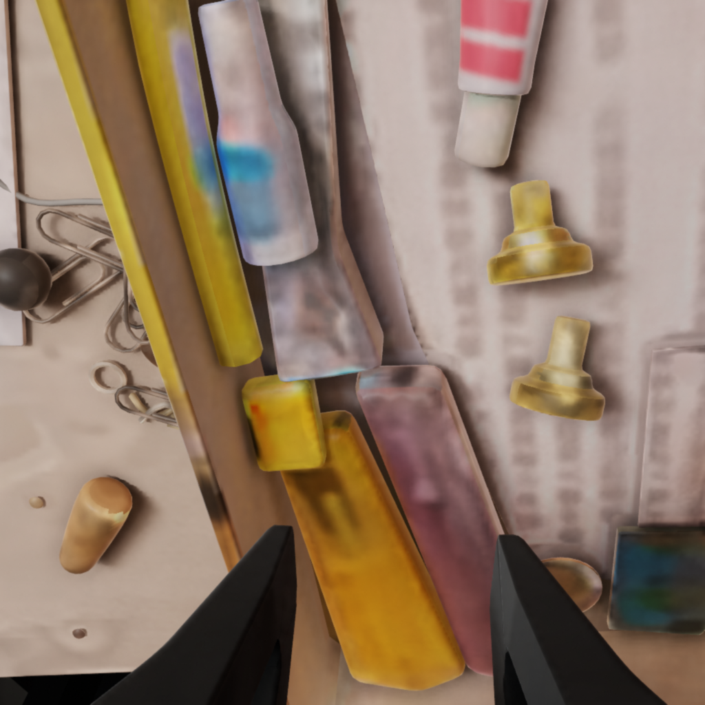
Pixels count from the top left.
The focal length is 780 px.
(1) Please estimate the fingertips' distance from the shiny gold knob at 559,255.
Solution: The shiny gold knob at 559,255 lies roughly 5.7 centimetres from the fingertips.
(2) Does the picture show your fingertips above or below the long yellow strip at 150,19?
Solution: The fingertips appear below the long yellow strip at 150,19 in the picture.
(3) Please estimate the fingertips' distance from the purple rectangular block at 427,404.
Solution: The purple rectangular block at 427,404 lies roughly 4.6 centimetres from the fingertips.
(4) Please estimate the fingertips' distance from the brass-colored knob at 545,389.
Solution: The brass-colored knob at 545,389 lies roughly 5.0 centimetres from the fingertips.
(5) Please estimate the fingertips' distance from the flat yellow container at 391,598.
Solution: The flat yellow container at 391,598 lies roughly 6.9 centimetres from the fingertips.
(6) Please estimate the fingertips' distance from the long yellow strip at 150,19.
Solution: The long yellow strip at 150,19 lies roughly 8.4 centimetres from the fingertips.
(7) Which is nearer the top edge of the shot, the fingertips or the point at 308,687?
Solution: The fingertips are nearer the top of the shot than the point at 308,687.
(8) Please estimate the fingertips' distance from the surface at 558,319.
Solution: The surface at 558,319 lies roughly 6.2 centimetres from the fingertips.
